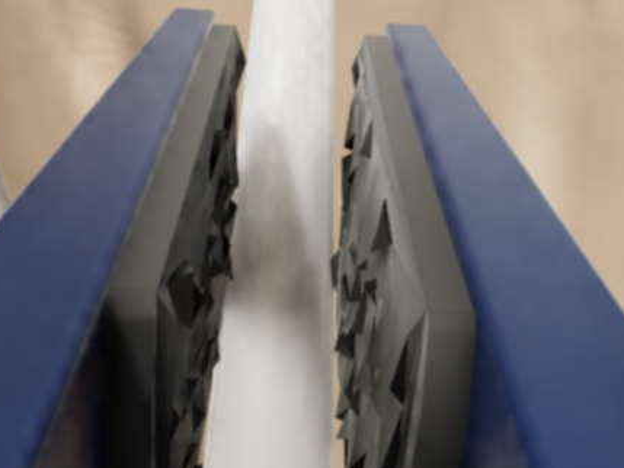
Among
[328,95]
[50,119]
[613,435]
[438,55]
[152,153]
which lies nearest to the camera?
[613,435]

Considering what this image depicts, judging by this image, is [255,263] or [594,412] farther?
[255,263]

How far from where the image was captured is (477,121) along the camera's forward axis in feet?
0.200

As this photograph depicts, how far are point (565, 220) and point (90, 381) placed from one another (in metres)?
0.205

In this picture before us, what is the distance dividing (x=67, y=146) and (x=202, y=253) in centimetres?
1.1

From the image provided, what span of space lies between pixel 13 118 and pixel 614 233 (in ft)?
0.470

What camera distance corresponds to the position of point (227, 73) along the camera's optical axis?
7.3cm

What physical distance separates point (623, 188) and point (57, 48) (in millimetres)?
141

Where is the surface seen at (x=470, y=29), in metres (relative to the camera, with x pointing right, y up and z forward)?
(0.039, 0.050, 0.237)

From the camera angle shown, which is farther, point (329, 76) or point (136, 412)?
point (329, 76)

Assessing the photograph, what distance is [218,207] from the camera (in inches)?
2.58

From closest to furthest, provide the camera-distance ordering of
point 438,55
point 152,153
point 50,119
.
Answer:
point 152,153
point 438,55
point 50,119

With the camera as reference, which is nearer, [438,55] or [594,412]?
[594,412]

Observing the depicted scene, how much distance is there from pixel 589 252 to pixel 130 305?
0.206 m

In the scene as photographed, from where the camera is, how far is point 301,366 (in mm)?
92

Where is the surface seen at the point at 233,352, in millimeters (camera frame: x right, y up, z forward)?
(-8, -11, 93)

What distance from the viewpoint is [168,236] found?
1.74 inches

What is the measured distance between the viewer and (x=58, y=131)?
0.595 ft

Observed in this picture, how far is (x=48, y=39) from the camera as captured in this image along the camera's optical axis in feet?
0.593

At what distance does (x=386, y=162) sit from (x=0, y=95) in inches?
5.43

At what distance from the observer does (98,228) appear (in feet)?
0.139

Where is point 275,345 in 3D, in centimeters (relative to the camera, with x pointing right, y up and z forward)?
(-0.3, -1.1, 9.2)

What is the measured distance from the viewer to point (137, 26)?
0.195 metres
